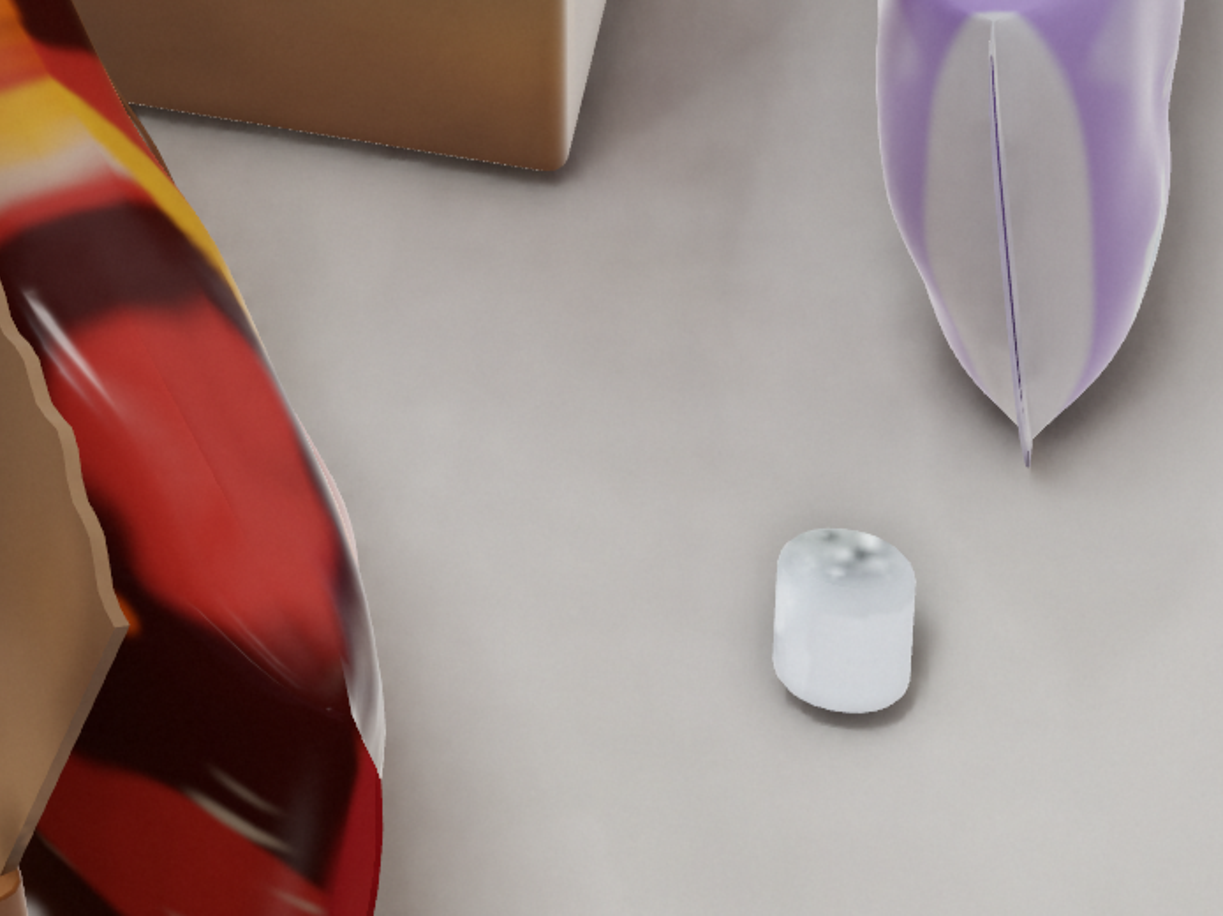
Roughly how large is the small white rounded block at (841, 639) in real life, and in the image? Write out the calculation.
Physical size ≈ 2.7 cm
Edge pixels: (838, 711), (848, 530)
Size in the image = √((848 - 838)² + (711 - 530)²) = 181 px
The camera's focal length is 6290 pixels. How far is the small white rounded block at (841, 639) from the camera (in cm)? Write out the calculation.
Depth = focal length · physical size / size in the image = 6290 · 2.7 / 181 = 93.8 cm
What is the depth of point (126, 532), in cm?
83.9
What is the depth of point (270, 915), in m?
0.851
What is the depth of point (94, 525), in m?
0.745
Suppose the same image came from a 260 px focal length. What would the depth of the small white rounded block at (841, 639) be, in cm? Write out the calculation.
Depth = focal length · physical size / size in the image = 260 · 2.7 / 181 = 3.9 cm
